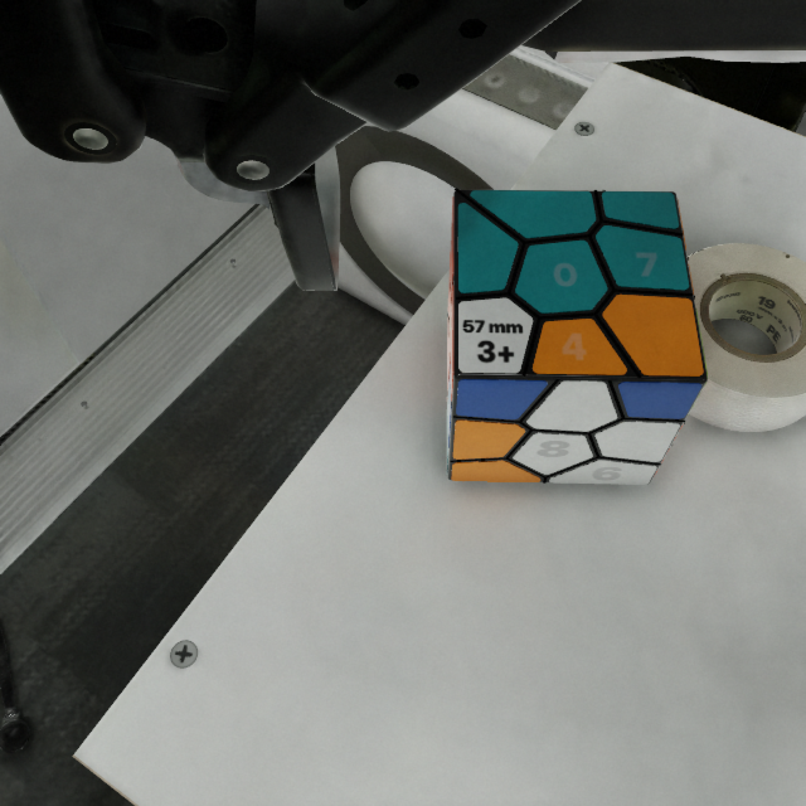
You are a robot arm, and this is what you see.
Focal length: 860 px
To fit around the puzzle cube, the fingers should spread 2 inches.
